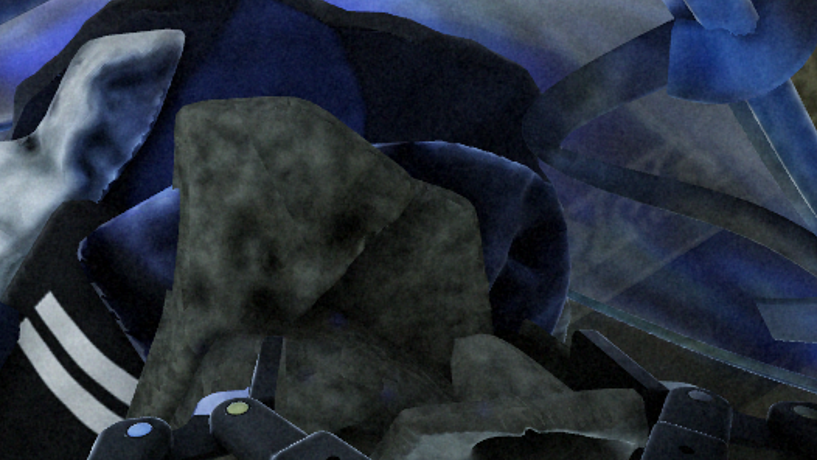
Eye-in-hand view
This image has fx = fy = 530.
> How far is point 194,296 displaced sideways from the gripper fingers? Tell me briefly.
Something like 79 mm left.
> How far forward, along the gripper's axis, is point 190,58 from the tips of the jaws? Tell me briefly.
Approximately 156 mm.
> Measure how far point 13,428 is from the gripper's fingertips. Answer in a sentence.
That's about 207 mm.
> Identify whether point 190,58 is left or right of the gripper in the image. Tell me briefly.
Should be left.
> Identify whether the end effector should move up or down in the wrist image to point at point 190,58. Answer in a sentence.
Head up to aim at point 190,58.
> How far should the end effector advance along its axis to be level with point 194,296? Tell me briefly.
About 32 mm, forward only.
